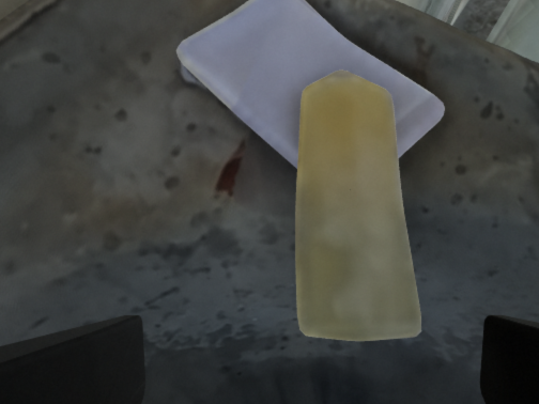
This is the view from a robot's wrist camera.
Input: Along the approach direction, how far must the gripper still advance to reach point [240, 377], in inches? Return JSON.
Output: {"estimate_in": 7.3}
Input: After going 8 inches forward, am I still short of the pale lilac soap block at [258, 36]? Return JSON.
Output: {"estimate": false}
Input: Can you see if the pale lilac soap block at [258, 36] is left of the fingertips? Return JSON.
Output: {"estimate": true}
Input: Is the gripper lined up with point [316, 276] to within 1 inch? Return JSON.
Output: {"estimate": true}
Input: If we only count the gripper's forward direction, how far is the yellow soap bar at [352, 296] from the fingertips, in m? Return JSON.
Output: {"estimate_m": 0.049}
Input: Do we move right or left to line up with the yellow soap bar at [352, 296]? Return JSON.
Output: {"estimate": "right"}
